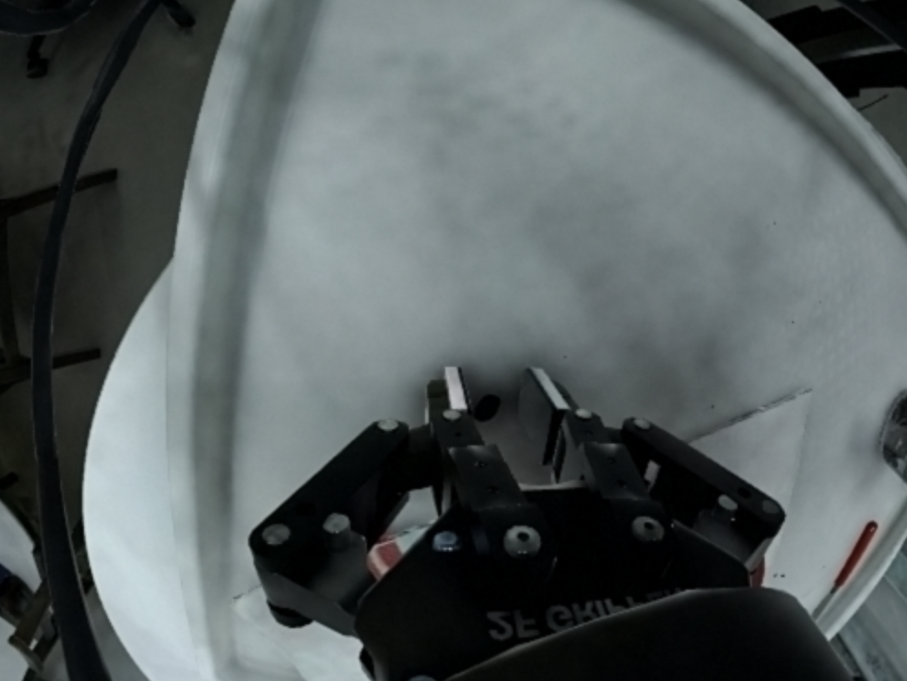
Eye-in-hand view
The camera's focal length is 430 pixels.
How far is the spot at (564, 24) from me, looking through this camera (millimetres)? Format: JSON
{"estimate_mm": 111}
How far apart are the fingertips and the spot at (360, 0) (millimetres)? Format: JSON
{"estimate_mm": 160}
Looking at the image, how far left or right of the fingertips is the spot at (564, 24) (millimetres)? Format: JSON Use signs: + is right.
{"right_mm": 25}
